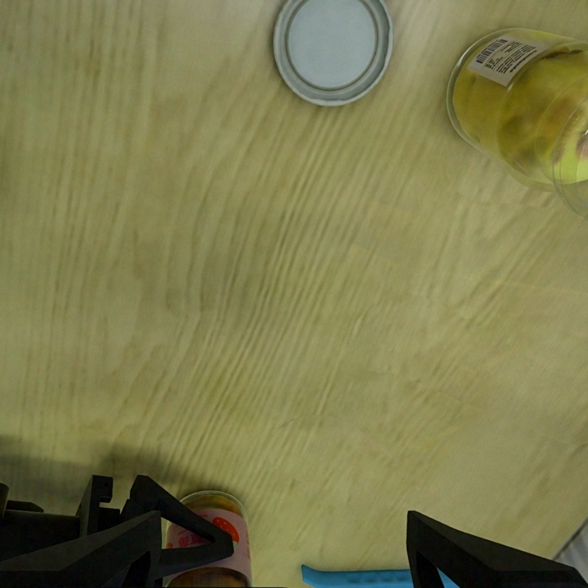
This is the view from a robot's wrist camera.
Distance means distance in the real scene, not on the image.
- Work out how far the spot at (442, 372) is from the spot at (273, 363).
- 4.8 inches
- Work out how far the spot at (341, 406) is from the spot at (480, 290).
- 5.0 inches
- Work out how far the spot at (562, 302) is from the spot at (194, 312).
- 9.7 inches
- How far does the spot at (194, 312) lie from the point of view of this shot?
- 13.9 inches
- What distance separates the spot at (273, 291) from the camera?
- 13.9 inches
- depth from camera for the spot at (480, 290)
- 14.5 inches
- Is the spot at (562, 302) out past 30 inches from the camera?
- no
